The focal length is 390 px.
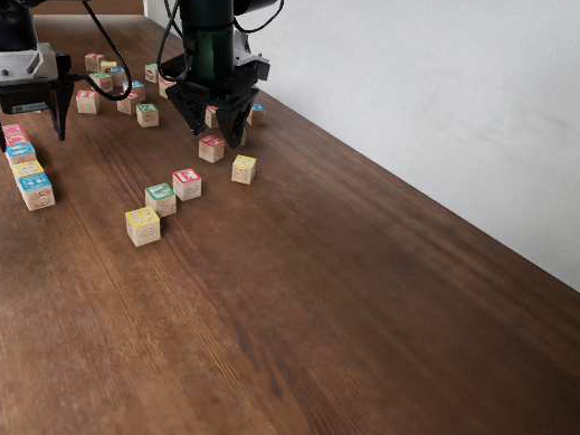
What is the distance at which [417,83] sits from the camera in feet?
1.984

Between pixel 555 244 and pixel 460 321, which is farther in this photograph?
pixel 555 244

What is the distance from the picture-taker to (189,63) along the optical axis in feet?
1.406

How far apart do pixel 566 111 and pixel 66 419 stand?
0.606 meters

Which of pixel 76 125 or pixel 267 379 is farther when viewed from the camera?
pixel 76 125

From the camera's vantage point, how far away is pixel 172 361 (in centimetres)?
35.9

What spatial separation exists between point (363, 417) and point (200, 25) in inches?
16.15

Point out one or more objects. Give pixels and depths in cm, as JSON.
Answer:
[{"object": "wooden block", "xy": [188, 177], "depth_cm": 53.6}, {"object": "letter block", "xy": [27, 170], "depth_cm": 49.1}]

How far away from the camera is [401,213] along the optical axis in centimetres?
60.3

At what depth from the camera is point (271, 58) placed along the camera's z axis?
33.50 inches

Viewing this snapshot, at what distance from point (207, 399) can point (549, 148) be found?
496mm

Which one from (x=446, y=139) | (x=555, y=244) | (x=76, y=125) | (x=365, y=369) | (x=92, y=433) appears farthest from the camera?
(x=76, y=125)

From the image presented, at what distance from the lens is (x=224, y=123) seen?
462mm

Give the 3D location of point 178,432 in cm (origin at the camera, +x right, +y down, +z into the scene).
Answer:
(-8.8, 16.9, 31.5)

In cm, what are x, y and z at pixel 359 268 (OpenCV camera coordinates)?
(8.7, 6.4, 49.2)

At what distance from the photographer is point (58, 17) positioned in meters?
1.102

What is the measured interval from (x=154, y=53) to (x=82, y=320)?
825mm

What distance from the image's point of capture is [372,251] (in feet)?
1.714
